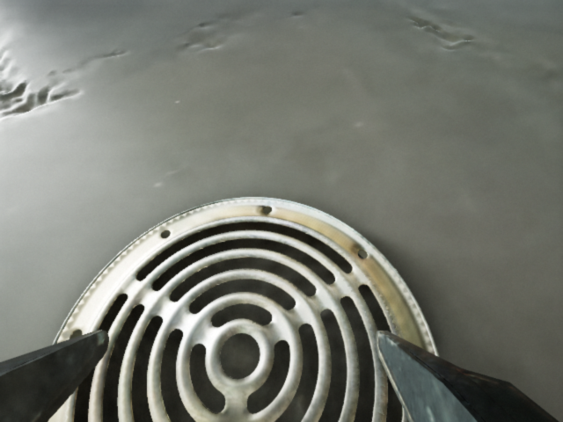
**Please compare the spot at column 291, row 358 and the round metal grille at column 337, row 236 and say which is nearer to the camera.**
The spot at column 291, row 358

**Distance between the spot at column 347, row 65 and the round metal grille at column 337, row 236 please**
Approximately 0.189 metres

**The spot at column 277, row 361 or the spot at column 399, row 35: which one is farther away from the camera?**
The spot at column 399, row 35

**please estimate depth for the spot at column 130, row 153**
Approximately 0.178 metres

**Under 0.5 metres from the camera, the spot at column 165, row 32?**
Yep

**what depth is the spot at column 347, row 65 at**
Approximately 0.240 metres

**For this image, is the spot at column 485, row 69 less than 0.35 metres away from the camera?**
Yep

